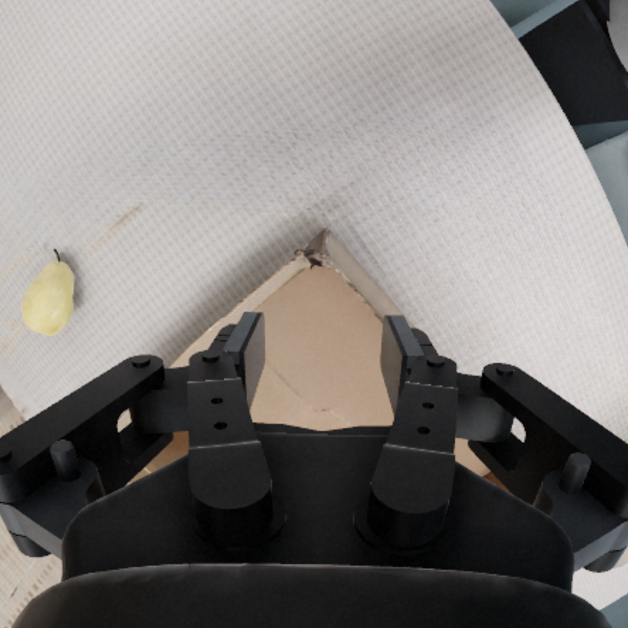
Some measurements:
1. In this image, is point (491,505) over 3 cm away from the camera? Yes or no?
Yes
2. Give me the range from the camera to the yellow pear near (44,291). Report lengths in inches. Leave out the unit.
14.4
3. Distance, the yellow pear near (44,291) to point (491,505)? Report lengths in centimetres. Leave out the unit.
42.6
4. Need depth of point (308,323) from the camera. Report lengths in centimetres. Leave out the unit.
40.9
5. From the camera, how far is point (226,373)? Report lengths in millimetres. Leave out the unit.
106
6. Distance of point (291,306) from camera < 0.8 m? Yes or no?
Yes
